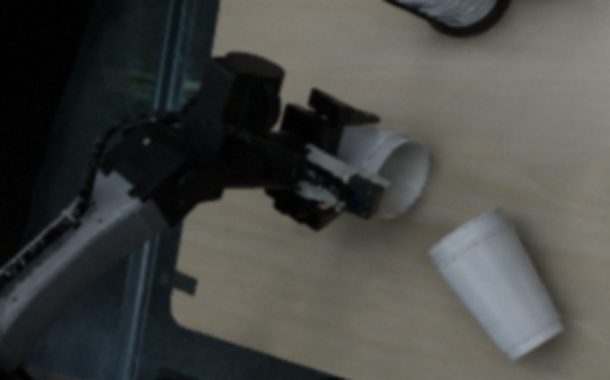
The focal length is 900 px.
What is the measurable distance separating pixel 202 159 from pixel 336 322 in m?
0.32

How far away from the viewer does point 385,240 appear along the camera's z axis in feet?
3.26

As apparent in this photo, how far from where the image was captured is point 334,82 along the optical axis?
1.05m

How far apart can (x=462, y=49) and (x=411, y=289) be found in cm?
26.2

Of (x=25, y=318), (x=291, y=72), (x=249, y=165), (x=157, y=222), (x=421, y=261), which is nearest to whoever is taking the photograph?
(x=25, y=318)

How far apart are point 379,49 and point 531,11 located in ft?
0.59

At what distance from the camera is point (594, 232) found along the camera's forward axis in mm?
862

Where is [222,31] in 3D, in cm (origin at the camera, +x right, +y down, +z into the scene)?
(-10.4, -20.1, 114.8)

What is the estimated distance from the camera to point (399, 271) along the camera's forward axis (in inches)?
38.58

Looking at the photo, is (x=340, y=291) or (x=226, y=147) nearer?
(x=226, y=147)

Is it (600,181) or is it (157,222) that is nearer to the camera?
(157,222)

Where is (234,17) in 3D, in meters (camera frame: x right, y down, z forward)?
(-0.088, -0.218, 1.139)

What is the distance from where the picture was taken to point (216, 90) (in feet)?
2.62

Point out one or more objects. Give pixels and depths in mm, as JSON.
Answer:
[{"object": "dark brown double cup holder", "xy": [495, 15], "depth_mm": 924}, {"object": "white cup", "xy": [495, 277], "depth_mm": 838}]

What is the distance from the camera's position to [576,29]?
2.910ft

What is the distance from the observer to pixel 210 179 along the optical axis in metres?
0.79

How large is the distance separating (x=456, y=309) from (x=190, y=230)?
0.38 m

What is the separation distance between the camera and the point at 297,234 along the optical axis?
3.477 ft
